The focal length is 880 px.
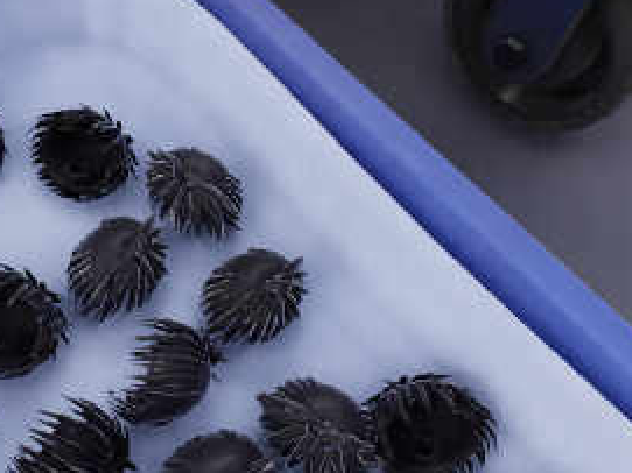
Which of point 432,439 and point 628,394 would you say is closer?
point 628,394

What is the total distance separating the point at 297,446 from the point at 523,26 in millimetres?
317

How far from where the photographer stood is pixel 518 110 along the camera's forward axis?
638 millimetres

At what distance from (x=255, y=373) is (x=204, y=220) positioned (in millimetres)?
83

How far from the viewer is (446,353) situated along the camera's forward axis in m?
0.446

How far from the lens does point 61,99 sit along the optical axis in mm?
508

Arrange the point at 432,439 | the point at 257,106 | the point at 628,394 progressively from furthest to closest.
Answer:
the point at 257,106
the point at 432,439
the point at 628,394

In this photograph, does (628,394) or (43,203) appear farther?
(43,203)

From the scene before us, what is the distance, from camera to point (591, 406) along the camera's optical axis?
407 mm

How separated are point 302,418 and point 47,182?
0.190 meters

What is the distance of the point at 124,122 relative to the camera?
509 millimetres

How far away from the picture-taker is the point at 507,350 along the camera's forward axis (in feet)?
1.386

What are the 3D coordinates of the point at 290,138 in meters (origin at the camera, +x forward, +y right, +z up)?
(0.466, -0.014, 0.051)

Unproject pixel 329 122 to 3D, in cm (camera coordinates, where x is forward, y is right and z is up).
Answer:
(45.6, 0.6, 5.8)

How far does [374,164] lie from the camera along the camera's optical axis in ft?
1.468

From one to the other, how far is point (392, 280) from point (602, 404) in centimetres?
10.8

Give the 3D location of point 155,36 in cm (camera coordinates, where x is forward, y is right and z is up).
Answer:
(50.5, -9.3, 11.7)

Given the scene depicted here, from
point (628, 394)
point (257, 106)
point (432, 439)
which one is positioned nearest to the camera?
point (628, 394)

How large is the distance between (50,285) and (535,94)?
37.4 cm

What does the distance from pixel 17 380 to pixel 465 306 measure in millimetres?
215

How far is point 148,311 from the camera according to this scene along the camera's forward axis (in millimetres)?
447

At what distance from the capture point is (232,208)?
462mm
